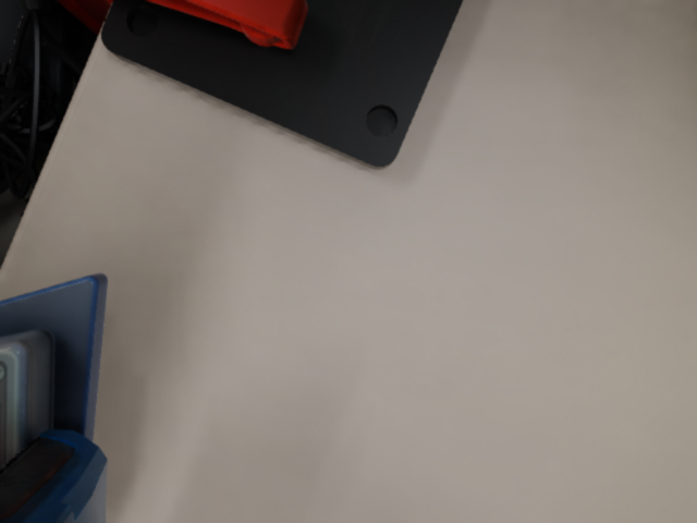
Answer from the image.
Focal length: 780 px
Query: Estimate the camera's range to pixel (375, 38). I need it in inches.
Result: Approximately 9.6 inches
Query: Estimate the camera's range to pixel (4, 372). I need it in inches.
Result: Approximately 6.5 inches
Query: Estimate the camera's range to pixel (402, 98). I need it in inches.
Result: Approximately 9.7 inches
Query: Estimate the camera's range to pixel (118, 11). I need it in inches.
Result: Approximately 9.6 inches
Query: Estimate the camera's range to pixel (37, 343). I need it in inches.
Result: Approximately 6.7 inches
